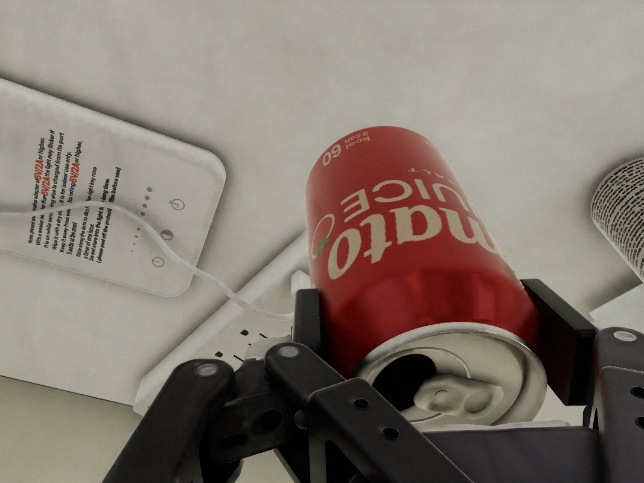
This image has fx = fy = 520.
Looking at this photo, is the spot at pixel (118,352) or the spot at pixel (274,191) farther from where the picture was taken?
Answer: The spot at pixel (118,352).
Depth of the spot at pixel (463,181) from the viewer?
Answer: 32.2 centimeters.
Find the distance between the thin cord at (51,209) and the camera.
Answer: 30.0 centimeters.
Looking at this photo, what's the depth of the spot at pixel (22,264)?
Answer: 34.8 centimeters.
